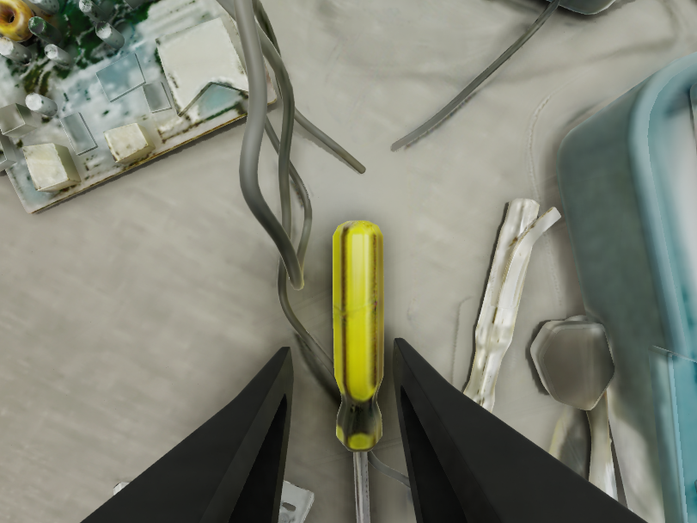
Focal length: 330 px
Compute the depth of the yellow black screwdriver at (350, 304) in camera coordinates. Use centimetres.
Estimated at 11.9 cm.
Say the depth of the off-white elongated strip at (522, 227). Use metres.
Maybe 0.127 m.
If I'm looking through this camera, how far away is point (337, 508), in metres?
Depth: 0.145 m.
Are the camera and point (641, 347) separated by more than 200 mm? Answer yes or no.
No
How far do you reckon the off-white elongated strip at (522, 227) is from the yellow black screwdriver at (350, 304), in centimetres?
That's roughly 7.3 cm.
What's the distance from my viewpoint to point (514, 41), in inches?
About 5.2 in.
